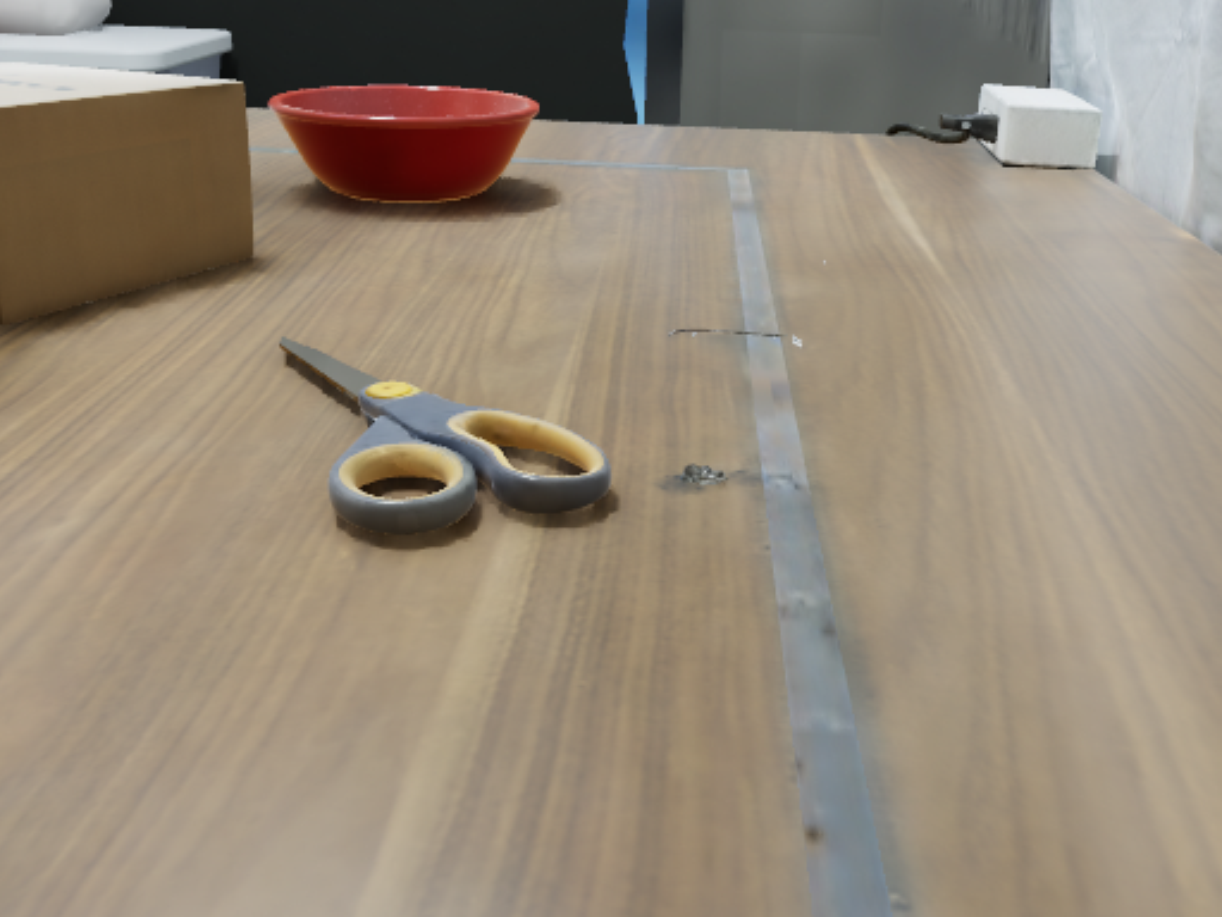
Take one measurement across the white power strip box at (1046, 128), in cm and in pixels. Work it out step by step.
True size ≈ 7.5 cm
Edge pixels: (997, 125), (1100, 132)
Size in the image = √((1100 - 997)² + (132 - 125)²) = 103 px
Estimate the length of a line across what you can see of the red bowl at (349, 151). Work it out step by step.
True size ≈ 13.1 cm
Edge pixels: (293, 144), (517, 144)
Size in the image = 517 - 293 = 224 px
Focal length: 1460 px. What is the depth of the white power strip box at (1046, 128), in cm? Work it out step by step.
Distance = focal length × true size / size in the image = 1460 × 7.5 / 103 = 106.3 cm
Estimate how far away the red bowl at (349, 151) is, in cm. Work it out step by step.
Distance = focal length × true size / size in the image = 1460 × 13.1 / 224 = 85.4 cm
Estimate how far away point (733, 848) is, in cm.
28.0
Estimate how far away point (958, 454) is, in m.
0.495
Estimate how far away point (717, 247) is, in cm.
79.2
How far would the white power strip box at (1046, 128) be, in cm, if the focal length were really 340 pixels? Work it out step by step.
Distance = focal length × true size / size in the image = 340 × 7.5 / 103 = 24.8 cm
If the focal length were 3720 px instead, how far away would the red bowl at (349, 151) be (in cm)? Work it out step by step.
Distance = focal length × true size / size in the image = 3720 × 13.1 / 224 = 217.6 cm
